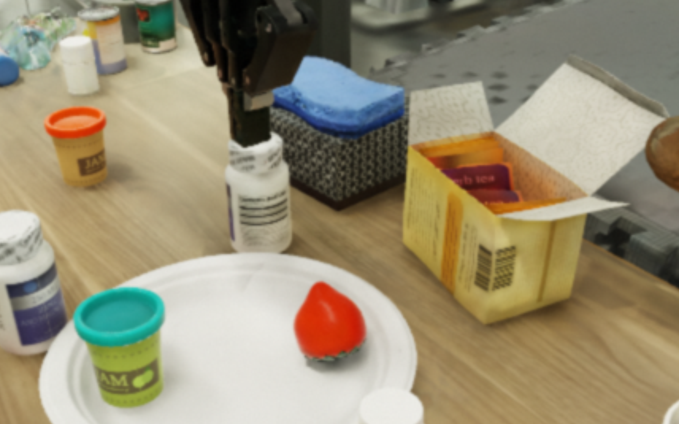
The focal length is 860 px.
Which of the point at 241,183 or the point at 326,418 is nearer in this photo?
the point at 326,418

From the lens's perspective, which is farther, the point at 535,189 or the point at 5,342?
the point at 535,189

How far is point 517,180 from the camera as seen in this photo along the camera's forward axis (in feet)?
2.006

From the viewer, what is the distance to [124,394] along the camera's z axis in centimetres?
47.8

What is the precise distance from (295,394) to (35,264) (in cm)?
17.4

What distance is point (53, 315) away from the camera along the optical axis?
0.528 meters

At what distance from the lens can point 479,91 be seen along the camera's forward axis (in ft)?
2.068

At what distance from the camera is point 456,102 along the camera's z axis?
62.2 centimetres

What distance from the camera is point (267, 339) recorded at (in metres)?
0.543

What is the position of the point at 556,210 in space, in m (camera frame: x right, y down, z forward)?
(0.127, 0.000, 0.514)

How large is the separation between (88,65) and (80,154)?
8.49 inches

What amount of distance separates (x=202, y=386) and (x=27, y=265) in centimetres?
12.7

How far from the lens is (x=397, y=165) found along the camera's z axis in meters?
0.714

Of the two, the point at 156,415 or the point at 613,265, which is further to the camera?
the point at 613,265

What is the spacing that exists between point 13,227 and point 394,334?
9.38 inches

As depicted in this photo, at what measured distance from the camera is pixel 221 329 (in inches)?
21.72

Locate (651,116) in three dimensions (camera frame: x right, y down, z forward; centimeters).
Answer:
(19.4, -5.9, 55.3)
